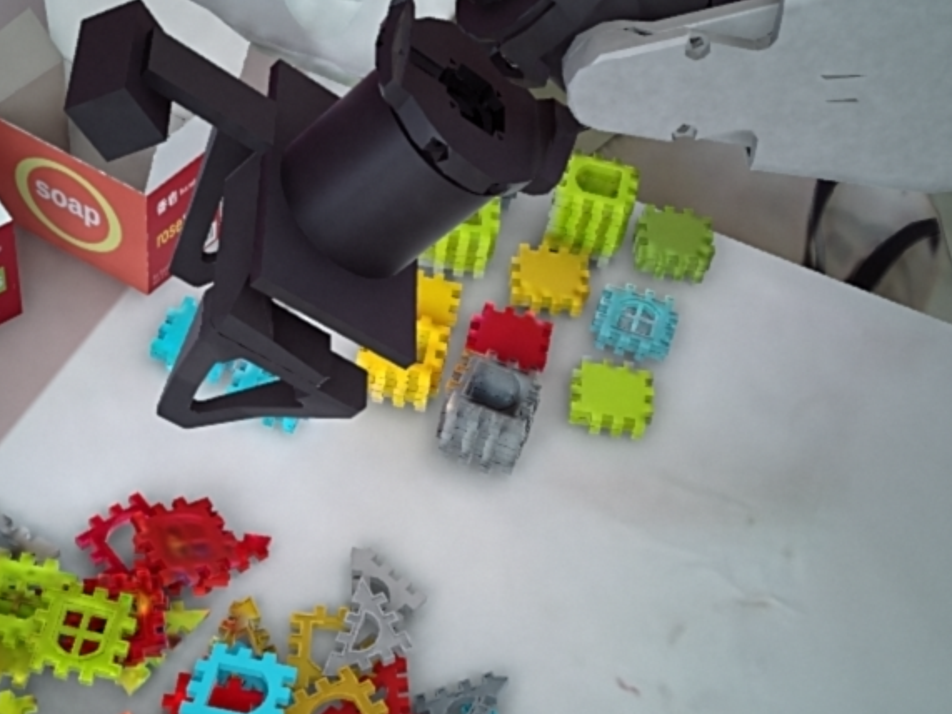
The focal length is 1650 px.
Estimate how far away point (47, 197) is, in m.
1.027
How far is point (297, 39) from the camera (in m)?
1.201
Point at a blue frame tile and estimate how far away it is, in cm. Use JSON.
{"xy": [217, 663], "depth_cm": 85.6}
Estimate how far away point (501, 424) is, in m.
0.952
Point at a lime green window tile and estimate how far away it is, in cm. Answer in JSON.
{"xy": [65, 601], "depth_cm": 85.9}
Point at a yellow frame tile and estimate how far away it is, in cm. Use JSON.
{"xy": [292, 713], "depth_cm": 85.0}
